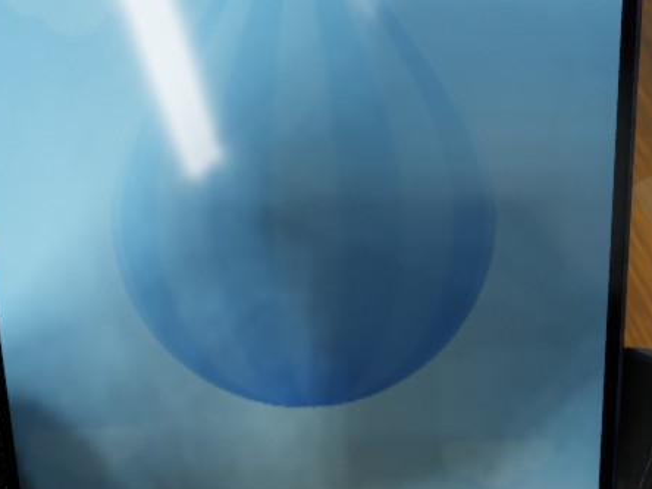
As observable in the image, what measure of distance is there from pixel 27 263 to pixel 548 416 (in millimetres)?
59

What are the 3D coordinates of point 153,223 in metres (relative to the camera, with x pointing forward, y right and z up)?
(0.061, -0.018, 0.002)

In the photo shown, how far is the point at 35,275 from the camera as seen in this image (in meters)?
0.062

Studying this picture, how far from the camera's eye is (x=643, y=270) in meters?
0.165

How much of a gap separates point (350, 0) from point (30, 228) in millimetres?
40

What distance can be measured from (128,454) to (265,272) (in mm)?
26

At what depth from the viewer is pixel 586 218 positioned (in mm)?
63

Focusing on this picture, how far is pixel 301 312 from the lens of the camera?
2.48 inches

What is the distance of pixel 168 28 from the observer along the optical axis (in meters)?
0.058

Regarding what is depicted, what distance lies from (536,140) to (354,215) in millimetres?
21

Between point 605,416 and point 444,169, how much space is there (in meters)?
0.034

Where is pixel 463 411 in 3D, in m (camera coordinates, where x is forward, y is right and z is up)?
(0.065, 0.016, -0.019)

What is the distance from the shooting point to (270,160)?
6.1 cm

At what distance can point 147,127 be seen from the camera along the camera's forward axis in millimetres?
60

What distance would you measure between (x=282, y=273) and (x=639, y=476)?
45mm

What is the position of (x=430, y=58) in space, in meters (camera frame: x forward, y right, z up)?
(0.060, 0.011, 0.019)

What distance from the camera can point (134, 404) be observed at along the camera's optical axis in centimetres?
6.4

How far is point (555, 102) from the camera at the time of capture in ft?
0.199
